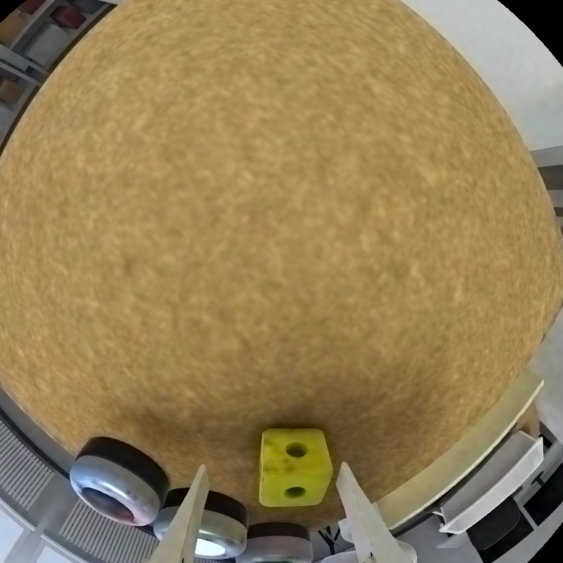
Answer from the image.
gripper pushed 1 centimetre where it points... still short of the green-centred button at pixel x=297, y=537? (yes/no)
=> yes
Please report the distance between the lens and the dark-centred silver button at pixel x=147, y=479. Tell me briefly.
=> About 12.7 centimetres from the camera.
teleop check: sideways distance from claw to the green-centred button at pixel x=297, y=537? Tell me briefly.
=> That's 2.5 centimetres right.
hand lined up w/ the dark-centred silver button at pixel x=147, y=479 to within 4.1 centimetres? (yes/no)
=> no
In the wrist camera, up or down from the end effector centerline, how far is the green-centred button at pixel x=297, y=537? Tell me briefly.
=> Approximately 12.7 centimetres down.
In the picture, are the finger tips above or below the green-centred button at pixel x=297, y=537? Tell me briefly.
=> The finger tips appear above the green-centred button at pixel x=297, y=537 in the picture.
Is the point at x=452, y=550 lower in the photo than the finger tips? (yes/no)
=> Yes.
